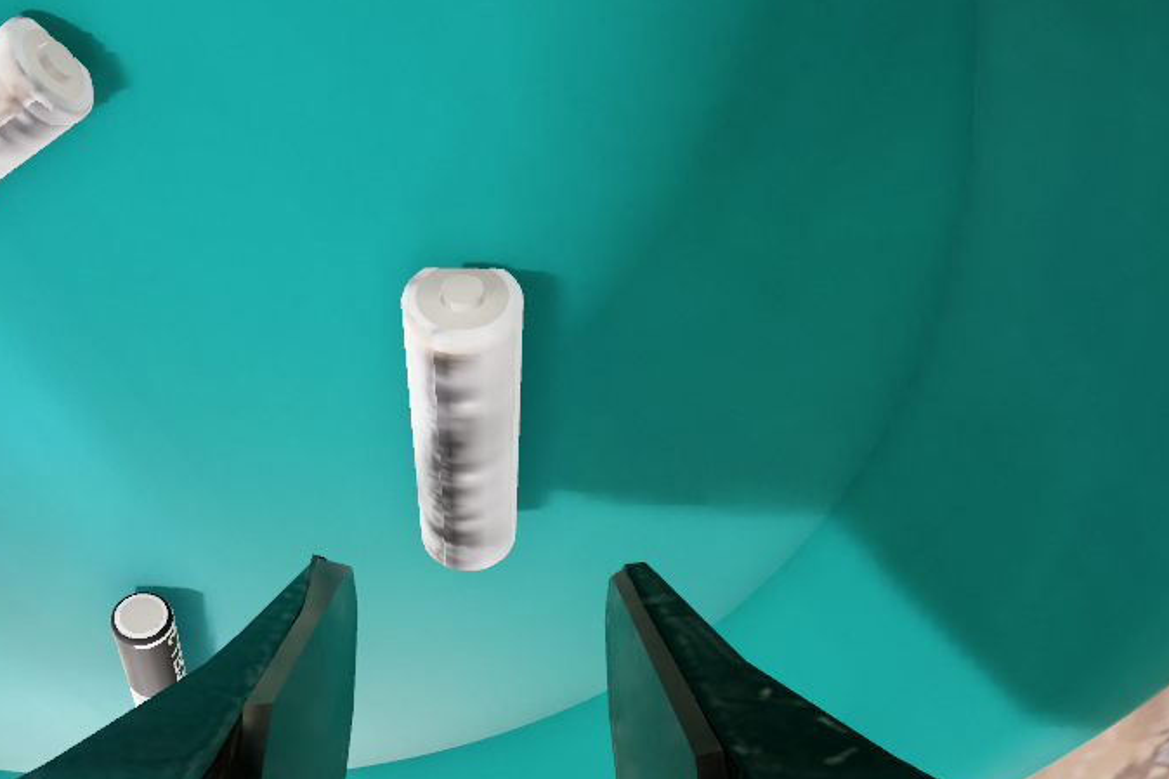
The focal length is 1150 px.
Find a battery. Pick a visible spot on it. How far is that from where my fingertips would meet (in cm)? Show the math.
Where the fingertips would meet: at (475, 555), depth ≈ 14.3 cm
Battery: at (457, 387), depth ≈ 13.6 cm
Ahead = object depth − fingertip depth = 13.6 − 14.3 = -0.7 cm
Right of the fingertips ≈ -0.2 cm
Down from the fingertips ≈ -2.0 cm
Straight-line distance = √(ahead² + right² + down²) = √((-0.7)² + (-0.2)² + (-2.0)²) = 2.1 cm
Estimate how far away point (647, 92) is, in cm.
11.5
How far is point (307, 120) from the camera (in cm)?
11.9
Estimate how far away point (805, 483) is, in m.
0.171
